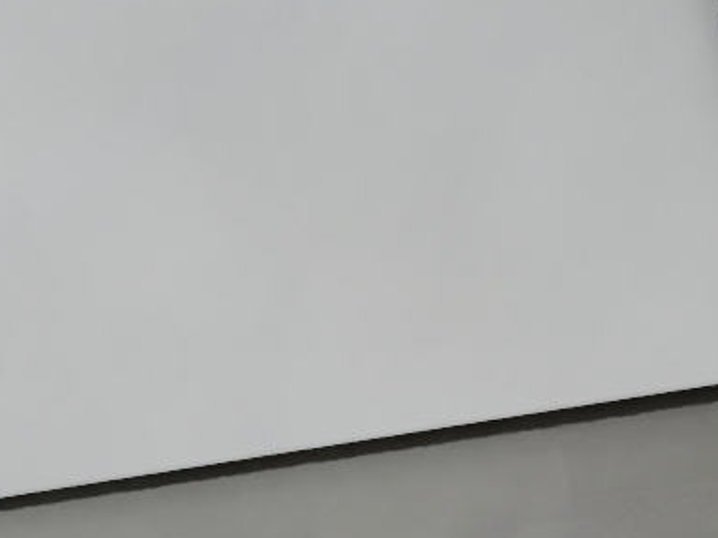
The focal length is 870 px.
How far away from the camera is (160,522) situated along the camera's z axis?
0.166 m

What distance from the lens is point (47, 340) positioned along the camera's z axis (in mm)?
166

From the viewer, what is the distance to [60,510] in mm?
168

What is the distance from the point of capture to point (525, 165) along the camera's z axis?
0.163 m

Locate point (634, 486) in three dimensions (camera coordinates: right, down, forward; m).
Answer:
(0.053, 0.042, 0.161)

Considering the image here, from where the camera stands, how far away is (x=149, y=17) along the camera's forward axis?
0.565 ft

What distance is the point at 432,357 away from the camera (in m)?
0.160

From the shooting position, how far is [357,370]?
0.526 feet

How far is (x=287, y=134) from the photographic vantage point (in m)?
0.167

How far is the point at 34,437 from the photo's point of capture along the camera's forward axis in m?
0.164

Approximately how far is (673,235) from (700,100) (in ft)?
0.082

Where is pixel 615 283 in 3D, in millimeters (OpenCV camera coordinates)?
(47, 3, 159)

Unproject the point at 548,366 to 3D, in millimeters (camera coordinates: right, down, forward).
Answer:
(35, 18, 158)
